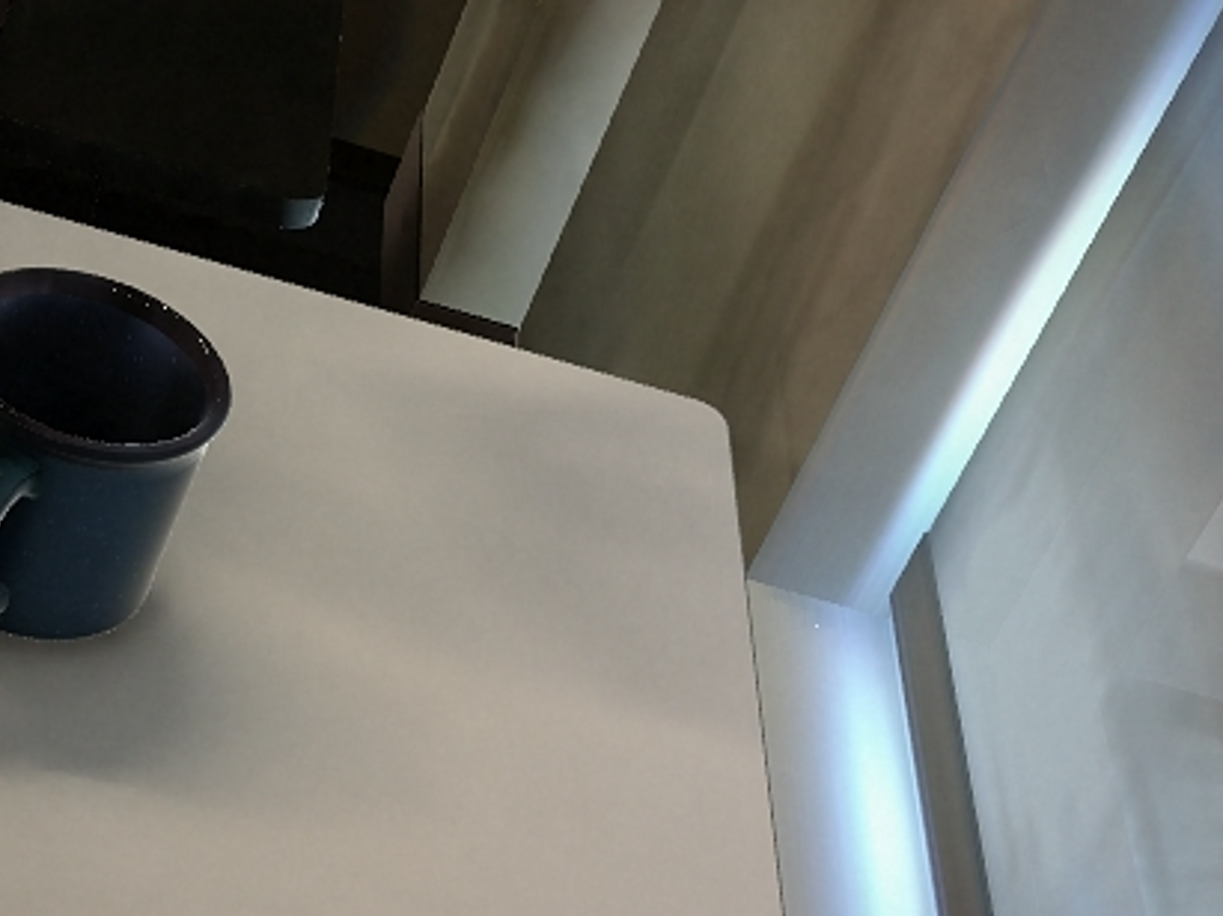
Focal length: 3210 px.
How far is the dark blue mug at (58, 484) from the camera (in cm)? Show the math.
Physical size ≈ 13.4 cm
Opposite edges: (25, 639), (105, 276)
Size in the image = sqrt((105 - 25)^2 + (639 - 276)^2) = 372 px
Distance from the camera = focal length * physical size / size in the image = 3210 * 13.4 / 372 = 115.6 cm
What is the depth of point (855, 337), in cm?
184.4
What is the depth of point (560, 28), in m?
2.590
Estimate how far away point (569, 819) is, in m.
1.168
